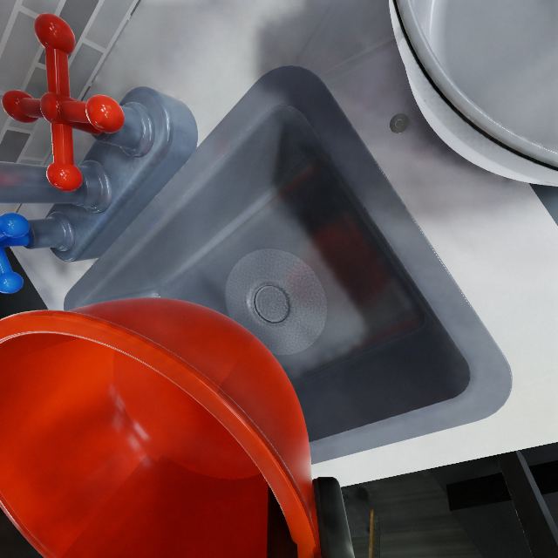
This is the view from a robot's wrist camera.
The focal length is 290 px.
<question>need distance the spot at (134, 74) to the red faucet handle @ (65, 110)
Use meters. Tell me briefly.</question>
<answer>Straight-line distance, the spot at (134, 74) to the red faucet handle @ (65, 110): 0.076m.</answer>
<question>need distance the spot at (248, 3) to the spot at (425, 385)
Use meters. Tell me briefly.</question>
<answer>Straight-line distance, the spot at (248, 3) to the spot at (425, 385): 0.202m.</answer>
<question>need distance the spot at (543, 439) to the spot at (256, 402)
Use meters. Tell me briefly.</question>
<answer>Straight-line distance, the spot at (543, 439) to the spot at (256, 402): 0.138m.</answer>
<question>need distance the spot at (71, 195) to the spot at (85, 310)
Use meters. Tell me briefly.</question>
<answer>Straight-line distance, the spot at (71, 195) to the spot at (85, 310): 0.104m.</answer>
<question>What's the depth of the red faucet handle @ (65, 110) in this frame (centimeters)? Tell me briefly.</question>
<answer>The estimated depth of the red faucet handle @ (65, 110) from the camera is 10.8cm.</answer>
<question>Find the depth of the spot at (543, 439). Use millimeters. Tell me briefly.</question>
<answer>The distance from the camera to the spot at (543, 439) is 126mm.</answer>
